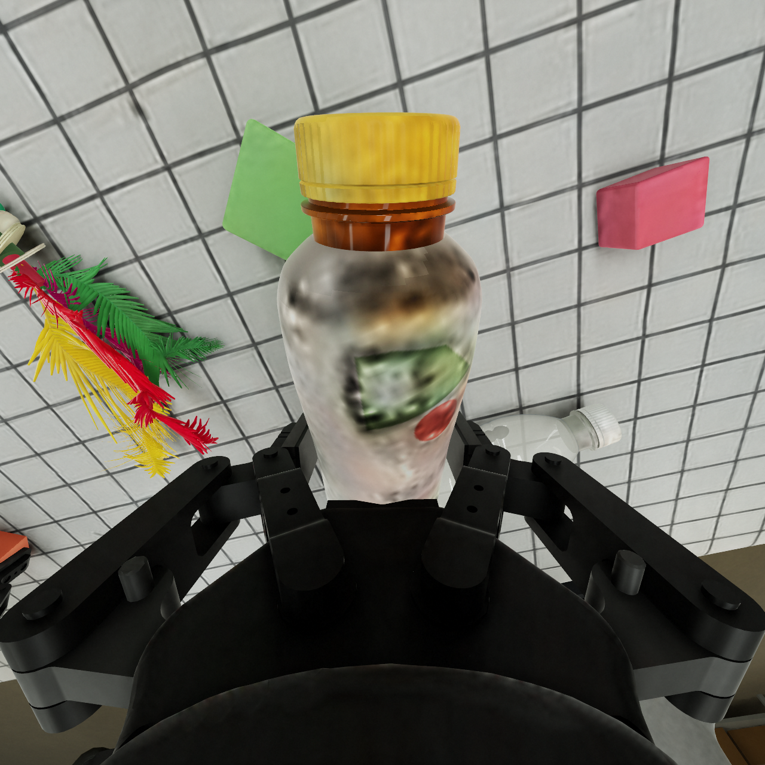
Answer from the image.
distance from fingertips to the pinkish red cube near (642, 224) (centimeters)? About 18 centimeters straight-line.
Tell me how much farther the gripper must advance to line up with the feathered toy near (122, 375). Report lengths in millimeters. Close to 61 millimeters.
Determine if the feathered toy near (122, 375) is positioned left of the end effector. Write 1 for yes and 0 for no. 1
